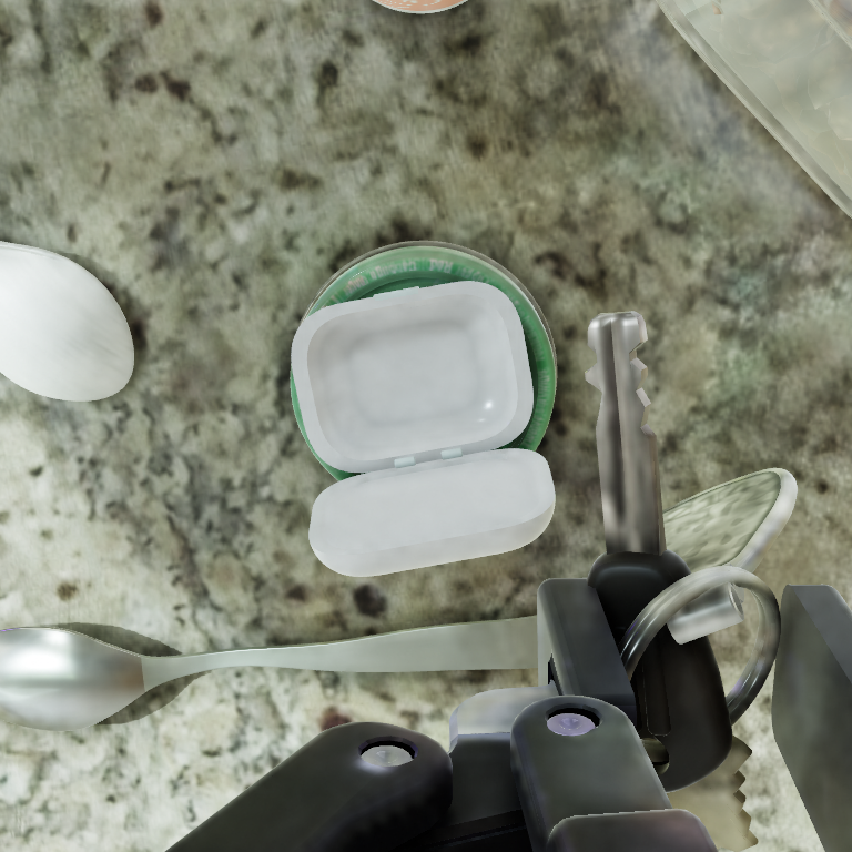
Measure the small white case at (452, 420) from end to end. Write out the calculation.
Physical size ≈ 5.8 cm
Edges: (311, 446), (532, 406)
Apparent size = √((532 − 311)² + (446 − 406)²) = 225 px
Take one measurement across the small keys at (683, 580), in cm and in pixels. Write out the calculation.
Physical size ≈ 2.2 cm
Edges: (587, 582), (762, 580)
Apparent size = √((762 − 587)² + (582 − 580)²) = 175 px
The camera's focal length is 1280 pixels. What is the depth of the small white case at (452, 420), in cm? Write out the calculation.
Distance = focal length × physical size / apparent size = 1280 × 5.8 / 225 = 33.0 cm
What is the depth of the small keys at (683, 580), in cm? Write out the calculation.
Distance = focal length × physical size / apparent size = 1280 × 2.2 / 175 = 16.1 cm
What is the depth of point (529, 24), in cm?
33.7
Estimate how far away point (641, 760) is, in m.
0.11
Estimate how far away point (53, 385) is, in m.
0.35
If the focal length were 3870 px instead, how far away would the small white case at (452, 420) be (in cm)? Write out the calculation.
Distance = focal length × physical size / apparent size = 3870 × 5.8 / 225 = 99.8 cm
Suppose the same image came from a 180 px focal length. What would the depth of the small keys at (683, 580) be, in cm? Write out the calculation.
Distance = focal length × physical size / apparent size = 180 × 2.2 / 175 = 2.3 cm
